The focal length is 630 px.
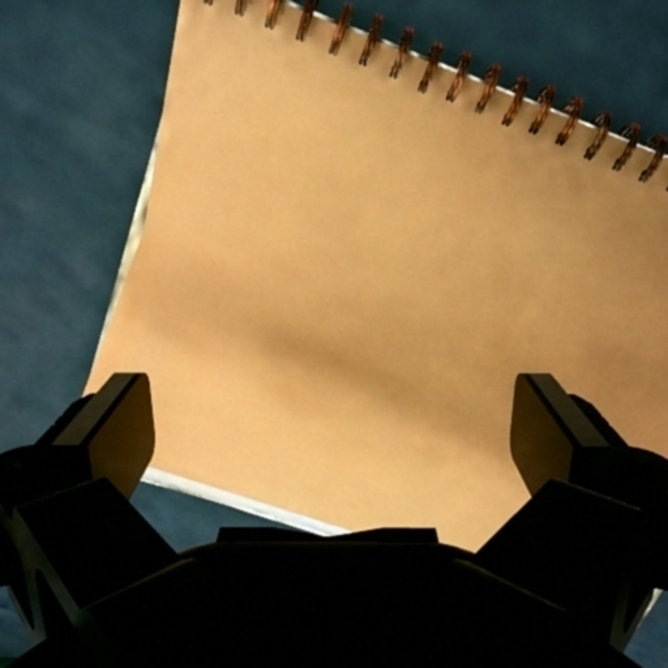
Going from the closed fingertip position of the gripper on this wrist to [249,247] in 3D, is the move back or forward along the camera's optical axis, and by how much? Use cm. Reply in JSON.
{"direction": "forward", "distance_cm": 2.8}

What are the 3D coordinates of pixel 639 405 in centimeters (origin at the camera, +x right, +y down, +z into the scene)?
(9.7, 2.3, 20.1)

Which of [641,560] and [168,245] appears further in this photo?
[168,245]

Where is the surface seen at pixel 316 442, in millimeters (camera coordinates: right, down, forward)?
(-6, 35, 206)

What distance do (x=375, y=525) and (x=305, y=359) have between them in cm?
6.5

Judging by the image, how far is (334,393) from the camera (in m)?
0.200

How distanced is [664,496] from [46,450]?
100mm

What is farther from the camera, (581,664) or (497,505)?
(497,505)

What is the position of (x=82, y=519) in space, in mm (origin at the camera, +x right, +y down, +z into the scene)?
(-33, 24, 82)

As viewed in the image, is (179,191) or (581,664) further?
(179,191)

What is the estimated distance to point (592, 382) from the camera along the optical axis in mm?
198

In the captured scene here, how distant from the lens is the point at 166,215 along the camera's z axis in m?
0.181

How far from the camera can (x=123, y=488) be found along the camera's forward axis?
13.0 centimetres

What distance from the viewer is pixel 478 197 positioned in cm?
17.9

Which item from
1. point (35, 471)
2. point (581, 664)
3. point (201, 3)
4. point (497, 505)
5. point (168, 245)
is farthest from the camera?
point (497, 505)

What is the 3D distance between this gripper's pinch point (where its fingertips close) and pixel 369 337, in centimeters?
4.2

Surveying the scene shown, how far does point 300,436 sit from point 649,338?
4.41 inches

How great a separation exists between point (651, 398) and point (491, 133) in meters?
0.098

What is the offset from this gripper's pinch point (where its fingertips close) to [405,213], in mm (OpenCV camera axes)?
(21, -50, 25)

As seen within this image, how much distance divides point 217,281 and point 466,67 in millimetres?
91

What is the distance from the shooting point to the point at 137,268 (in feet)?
0.612

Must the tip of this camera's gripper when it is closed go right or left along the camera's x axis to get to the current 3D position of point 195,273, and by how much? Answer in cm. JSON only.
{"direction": "left", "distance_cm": 4.1}

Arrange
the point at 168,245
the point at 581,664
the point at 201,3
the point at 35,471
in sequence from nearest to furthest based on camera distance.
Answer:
the point at 581,664 → the point at 35,471 → the point at 201,3 → the point at 168,245

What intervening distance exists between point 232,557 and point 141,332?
0.402 feet

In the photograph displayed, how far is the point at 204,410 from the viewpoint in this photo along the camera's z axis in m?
0.202

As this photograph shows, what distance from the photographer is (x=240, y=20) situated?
6.47 inches

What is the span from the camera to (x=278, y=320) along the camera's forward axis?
192 millimetres
